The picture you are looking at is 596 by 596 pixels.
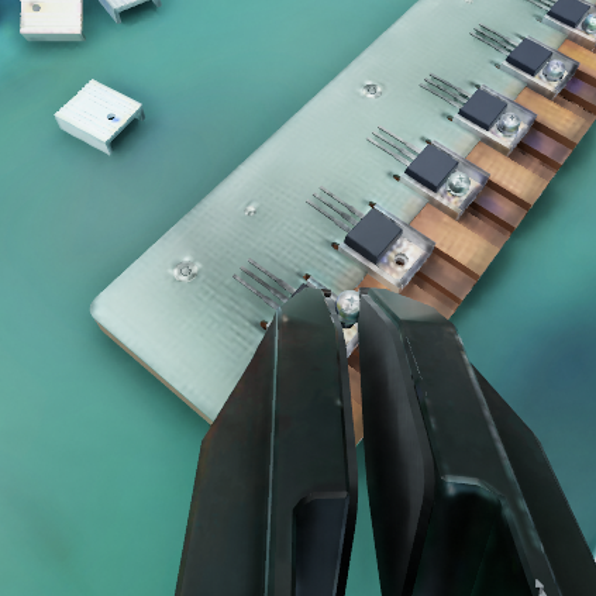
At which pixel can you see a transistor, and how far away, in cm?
(376, 245), 13.5 cm

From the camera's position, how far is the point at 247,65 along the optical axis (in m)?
0.17

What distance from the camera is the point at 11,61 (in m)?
0.17

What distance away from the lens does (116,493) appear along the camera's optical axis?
12.2 cm

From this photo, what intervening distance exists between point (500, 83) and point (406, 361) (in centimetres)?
11.9

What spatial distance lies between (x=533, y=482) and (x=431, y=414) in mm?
13

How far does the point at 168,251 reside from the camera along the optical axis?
0.14 metres

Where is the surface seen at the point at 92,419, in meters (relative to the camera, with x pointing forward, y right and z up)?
(0.128, -0.042, -0.025)

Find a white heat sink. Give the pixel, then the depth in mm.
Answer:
(90, 119), 154 mm

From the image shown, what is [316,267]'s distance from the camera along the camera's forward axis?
0.446ft

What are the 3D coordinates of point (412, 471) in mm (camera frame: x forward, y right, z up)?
(64, 12, -17)

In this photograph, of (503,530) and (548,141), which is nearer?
(503,530)

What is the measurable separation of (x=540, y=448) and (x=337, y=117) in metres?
0.11

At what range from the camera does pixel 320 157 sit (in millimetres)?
149

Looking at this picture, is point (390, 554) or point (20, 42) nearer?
point (390, 554)

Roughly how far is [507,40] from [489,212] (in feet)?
0.19

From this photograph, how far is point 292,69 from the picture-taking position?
0.563ft

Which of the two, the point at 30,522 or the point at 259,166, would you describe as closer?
the point at 30,522

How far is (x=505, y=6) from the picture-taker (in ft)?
0.57
